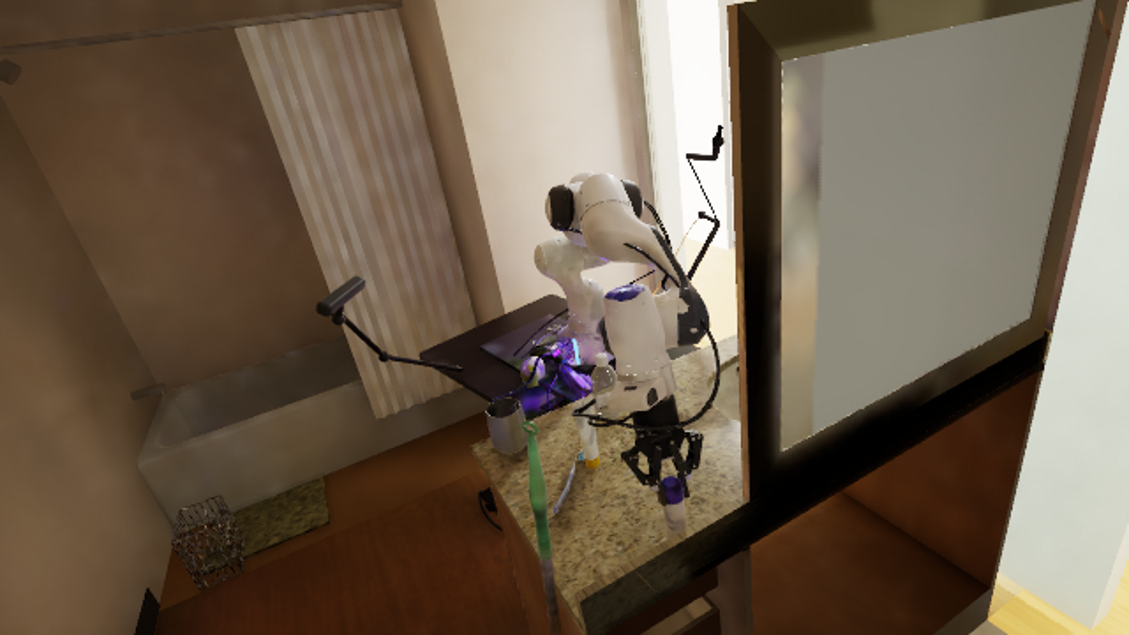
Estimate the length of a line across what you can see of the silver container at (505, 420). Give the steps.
Physical size ≈ 12.5 cm
Opposite edges: (500, 398), (514, 453)
Apparent size = sqrt((514 - 500)^2 + (453 - 398)^2) = 57 px
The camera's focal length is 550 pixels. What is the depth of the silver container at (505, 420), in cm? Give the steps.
Depth = focal length * physical size / apparent size = 550 * 12.5 / 57 = 120.6 cm
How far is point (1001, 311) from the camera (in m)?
1.085
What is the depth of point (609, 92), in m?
2.289
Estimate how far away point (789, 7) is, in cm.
64.2
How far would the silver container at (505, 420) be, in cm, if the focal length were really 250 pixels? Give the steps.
Depth = focal length * physical size / apparent size = 250 * 12.5 / 57 = 54.8 cm
